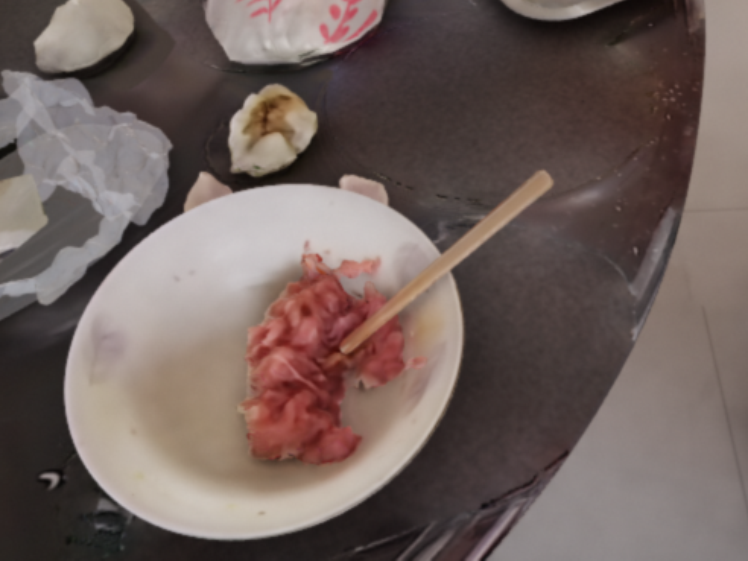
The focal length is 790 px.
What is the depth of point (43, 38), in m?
0.57
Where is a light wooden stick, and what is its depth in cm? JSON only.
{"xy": [456, 254], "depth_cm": 35.3}
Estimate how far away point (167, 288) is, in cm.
39.5
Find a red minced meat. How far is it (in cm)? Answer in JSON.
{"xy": [283, 423], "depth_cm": 35.5}
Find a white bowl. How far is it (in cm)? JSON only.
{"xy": [126, 365], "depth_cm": 37.1}
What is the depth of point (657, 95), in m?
0.49
